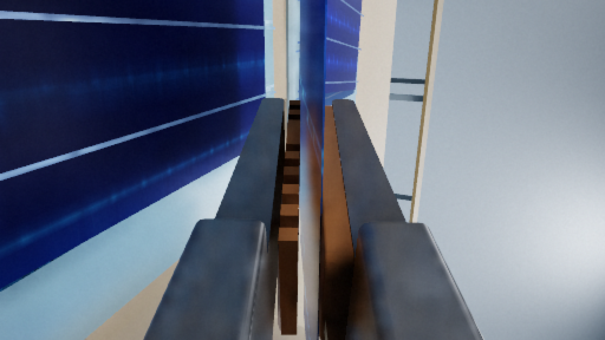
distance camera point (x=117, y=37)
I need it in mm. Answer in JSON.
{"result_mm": 120}

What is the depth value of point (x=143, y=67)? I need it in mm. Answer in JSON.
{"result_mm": 132}

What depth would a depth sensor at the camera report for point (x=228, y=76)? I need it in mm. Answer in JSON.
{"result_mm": 184}

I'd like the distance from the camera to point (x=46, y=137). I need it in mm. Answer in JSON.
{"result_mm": 102}

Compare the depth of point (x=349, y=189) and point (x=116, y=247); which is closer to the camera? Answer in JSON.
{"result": "point (x=349, y=189)"}

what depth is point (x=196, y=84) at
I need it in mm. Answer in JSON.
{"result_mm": 161}

